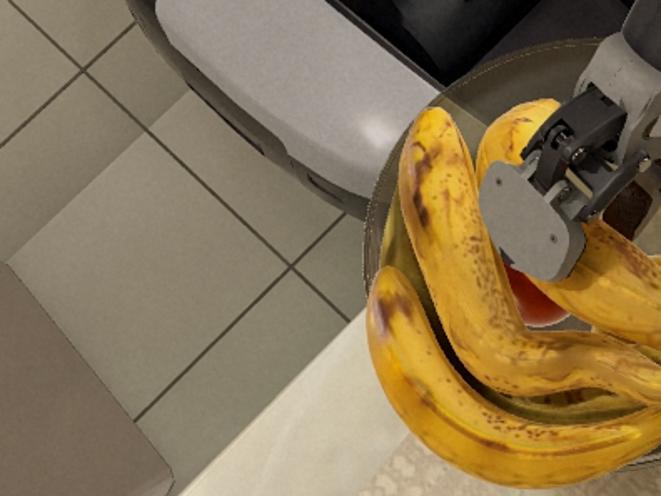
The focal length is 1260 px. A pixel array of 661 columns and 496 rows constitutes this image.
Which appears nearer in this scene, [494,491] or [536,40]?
[494,491]

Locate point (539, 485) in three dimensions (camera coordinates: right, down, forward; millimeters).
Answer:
(100, 114, 602)

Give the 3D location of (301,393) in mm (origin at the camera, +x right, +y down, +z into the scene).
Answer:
(-17, 86, 754)

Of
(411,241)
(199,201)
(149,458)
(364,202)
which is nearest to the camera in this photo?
(411,241)

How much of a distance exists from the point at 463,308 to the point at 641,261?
9.1 centimetres

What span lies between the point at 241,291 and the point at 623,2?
2.144 ft

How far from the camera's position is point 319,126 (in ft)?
4.82

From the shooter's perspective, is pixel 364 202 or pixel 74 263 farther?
pixel 74 263

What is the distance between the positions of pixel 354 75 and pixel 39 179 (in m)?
0.65

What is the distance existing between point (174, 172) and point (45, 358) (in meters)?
0.32

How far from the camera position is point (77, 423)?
1.75 meters

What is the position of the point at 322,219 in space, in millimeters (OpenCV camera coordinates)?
(-11, -40, 1792)

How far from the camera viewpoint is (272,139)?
154.4 cm

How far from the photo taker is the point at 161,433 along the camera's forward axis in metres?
1.73

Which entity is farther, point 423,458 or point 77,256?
point 77,256

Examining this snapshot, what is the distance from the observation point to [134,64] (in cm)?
193.8

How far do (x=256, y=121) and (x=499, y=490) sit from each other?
2.941 ft

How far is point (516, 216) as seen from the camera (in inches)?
22.87

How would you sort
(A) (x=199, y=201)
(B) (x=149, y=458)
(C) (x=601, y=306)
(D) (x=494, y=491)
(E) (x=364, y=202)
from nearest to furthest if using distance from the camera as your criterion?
(C) (x=601, y=306) < (D) (x=494, y=491) < (E) (x=364, y=202) < (B) (x=149, y=458) < (A) (x=199, y=201)

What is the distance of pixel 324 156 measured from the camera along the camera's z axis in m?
1.48

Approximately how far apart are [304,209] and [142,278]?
25.0cm

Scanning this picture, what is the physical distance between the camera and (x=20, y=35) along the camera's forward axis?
1.99 m

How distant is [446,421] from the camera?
2.024ft
